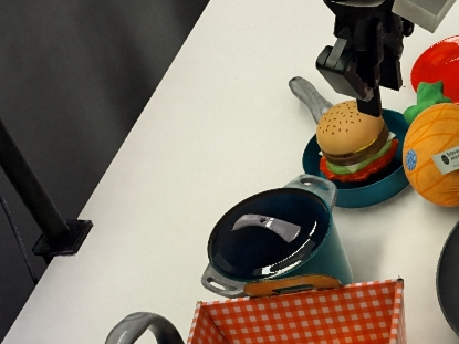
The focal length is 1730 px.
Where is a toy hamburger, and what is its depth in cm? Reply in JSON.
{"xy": [343, 125], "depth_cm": 160.5}
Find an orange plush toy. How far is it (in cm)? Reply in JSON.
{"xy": [435, 159], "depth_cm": 153.0}
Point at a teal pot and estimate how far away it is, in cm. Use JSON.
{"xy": [325, 257], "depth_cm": 147.6}
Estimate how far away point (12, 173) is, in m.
1.639
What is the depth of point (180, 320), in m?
1.569
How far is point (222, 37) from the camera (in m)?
1.895
